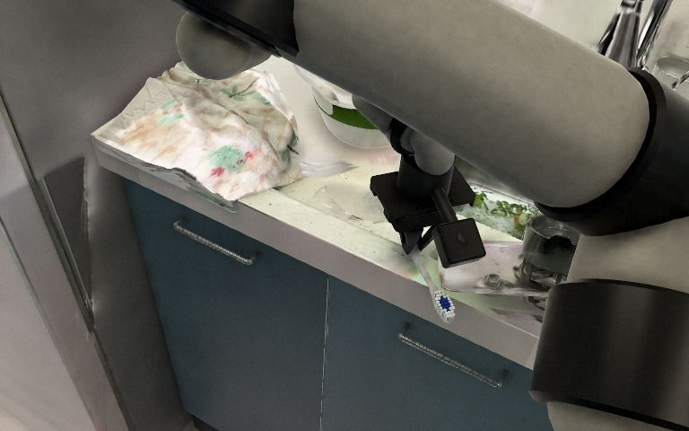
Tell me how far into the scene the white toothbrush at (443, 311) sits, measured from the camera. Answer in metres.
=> 0.672 m.
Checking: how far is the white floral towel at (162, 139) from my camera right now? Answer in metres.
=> 0.852 m.
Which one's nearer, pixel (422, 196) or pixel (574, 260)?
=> Pixel (574, 260).
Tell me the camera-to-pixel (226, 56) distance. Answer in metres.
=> 0.281 m.
